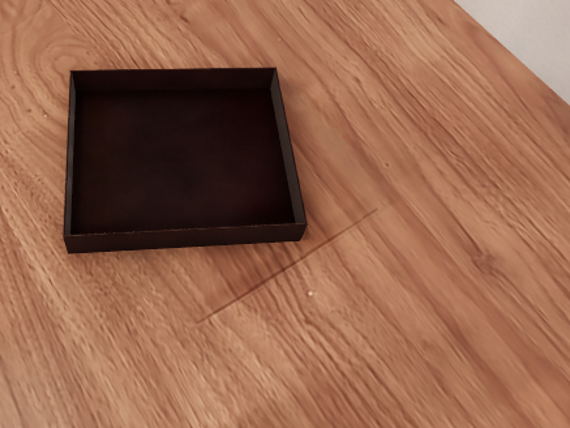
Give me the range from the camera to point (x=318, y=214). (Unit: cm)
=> ~36.0 cm
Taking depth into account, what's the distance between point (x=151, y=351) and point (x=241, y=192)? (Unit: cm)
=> ~10.7 cm
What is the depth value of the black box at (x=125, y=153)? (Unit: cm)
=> ~35.4 cm
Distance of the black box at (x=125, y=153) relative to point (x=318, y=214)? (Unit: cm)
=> ~12.2 cm
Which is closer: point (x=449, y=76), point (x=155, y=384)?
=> point (x=155, y=384)
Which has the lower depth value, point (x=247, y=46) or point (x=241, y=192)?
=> point (x=241, y=192)
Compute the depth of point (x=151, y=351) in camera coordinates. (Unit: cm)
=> ~30.2 cm
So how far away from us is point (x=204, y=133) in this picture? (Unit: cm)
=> ~37.2 cm
